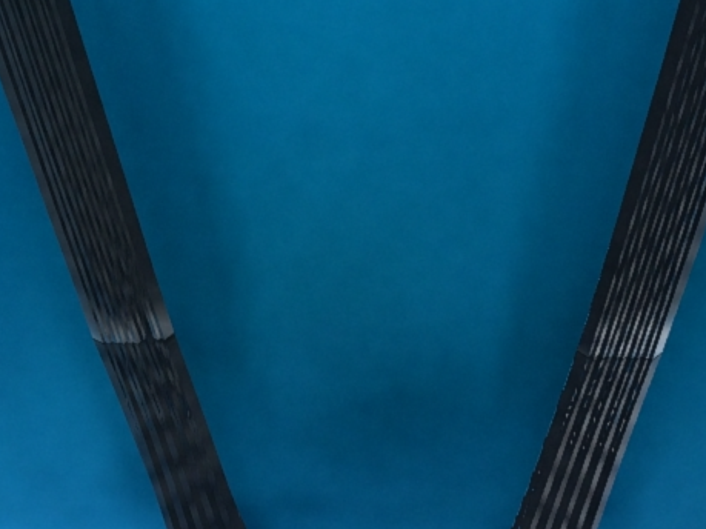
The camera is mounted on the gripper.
Q1. How far is pixel (556, 449) from where the picture was taken? Tell me briefly.
A1. Estimated at 10.3 centimetres.

Q2. How far is pixel (676, 192) from where the picture was taken? Tell me briefly.
A2. Estimated at 8.0 centimetres.

Q3. How far is pixel (89, 76) from where the picture was taken? Tell me briefly.
A3. Estimated at 7.6 centimetres.

Q4. How far is pixel (634, 262) from where the picture was taken? Tell me briefly.
A4. Estimated at 8.5 centimetres.

